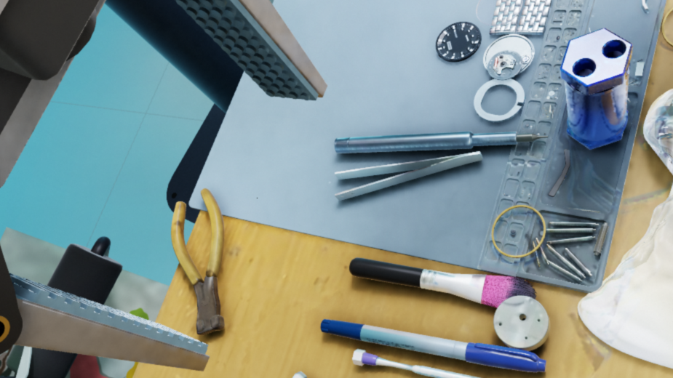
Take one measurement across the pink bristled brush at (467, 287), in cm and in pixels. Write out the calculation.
Real size: about 11.2 cm
Opposite edges: (350, 273), (536, 296)
Apparent size = sqrt((536 - 350)^2 + (296 - 273)^2) = 187 px
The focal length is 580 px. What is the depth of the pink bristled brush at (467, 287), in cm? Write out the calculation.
Depth = focal length * real size / apparent size = 580 * 11.2 / 187 = 34.7 cm
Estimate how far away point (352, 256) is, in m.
0.381
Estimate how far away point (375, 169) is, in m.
0.385
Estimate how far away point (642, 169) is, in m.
0.329
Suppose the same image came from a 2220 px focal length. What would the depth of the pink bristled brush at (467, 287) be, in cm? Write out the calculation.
Depth = focal length * real size / apparent size = 2220 * 11.2 / 187 = 133.0 cm
